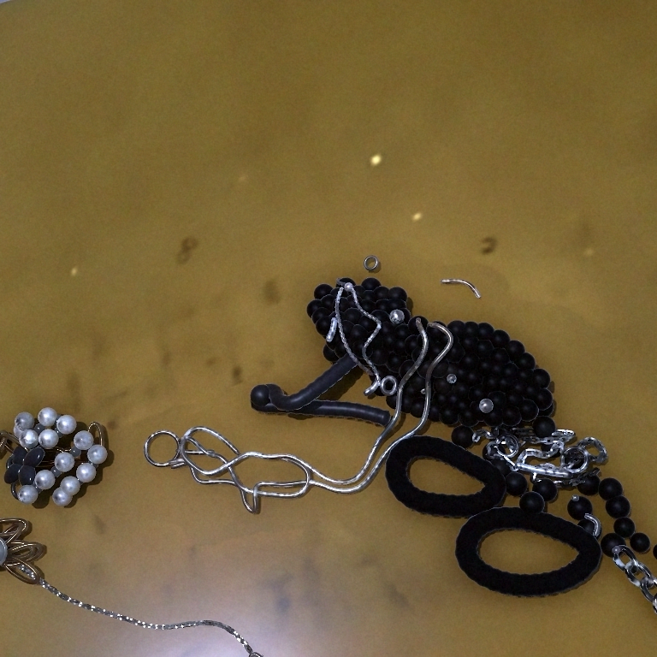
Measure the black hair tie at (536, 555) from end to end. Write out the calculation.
Real span ≈ 3.9 cm
Opposite edges: (456, 539), (596, 568)
Span in the image = √((596 − 456)² + (568 − 539)²) = 143 px
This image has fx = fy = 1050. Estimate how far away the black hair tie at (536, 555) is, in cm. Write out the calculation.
Distance from the camera = focal length × real span ÷ span in the image = 1050 × 3.9 ÷ 143 = 28.6 cm
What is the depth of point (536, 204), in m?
0.335
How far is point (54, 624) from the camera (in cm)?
30.0
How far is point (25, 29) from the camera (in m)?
0.378
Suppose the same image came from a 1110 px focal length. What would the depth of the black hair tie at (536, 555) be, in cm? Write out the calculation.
Distance from the camera = focal length × real span ÷ span in the image = 1110 × 3.9 ÷ 143 = 30.3 cm
